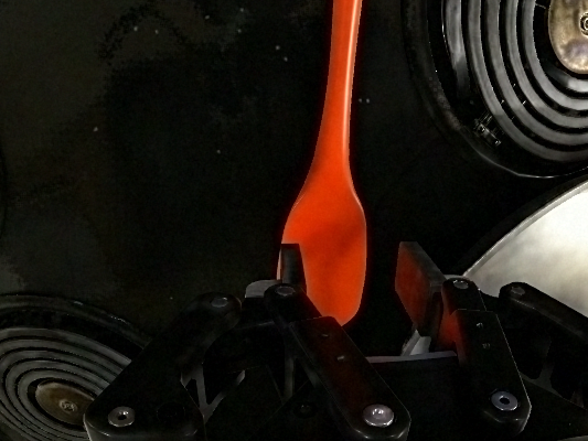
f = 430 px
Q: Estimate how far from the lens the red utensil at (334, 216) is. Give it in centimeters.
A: 24.4 cm
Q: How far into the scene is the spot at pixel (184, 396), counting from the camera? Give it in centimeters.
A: 7.9 cm
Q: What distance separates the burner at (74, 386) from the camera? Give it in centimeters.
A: 29.8 cm
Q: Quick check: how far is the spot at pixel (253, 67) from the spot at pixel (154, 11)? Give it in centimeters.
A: 5.8 cm
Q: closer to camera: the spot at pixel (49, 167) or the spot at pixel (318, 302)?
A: the spot at pixel (49, 167)
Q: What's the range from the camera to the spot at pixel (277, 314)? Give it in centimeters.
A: 11.1 cm
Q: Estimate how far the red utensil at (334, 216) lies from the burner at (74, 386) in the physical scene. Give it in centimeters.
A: 24.6 cm
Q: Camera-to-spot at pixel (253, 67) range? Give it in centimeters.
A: 20.9 cm
